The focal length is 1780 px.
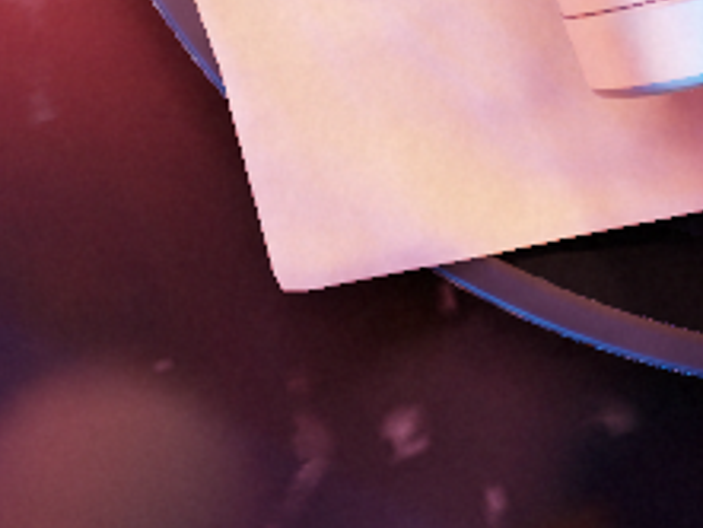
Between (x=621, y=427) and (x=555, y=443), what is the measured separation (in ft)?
0.043

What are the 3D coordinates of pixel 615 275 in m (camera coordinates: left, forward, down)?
(-0.049, 0.341, 0.002)

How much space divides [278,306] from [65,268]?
4.2 cm

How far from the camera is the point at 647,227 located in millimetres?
347

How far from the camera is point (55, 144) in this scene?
34.3 cm

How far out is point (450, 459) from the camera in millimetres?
351

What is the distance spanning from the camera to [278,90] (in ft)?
1.077

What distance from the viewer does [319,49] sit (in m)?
0.334

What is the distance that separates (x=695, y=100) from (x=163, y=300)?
10.7 centimetres

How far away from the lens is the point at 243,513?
349 millimetres

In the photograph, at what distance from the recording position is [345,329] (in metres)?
0.349

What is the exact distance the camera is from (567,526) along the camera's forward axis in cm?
35.3

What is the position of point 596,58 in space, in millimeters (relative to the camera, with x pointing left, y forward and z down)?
(-40, 302, -34)

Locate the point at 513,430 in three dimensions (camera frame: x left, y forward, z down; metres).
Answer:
(-0.031, 0.352, 0.032)

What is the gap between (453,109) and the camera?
33.9cm
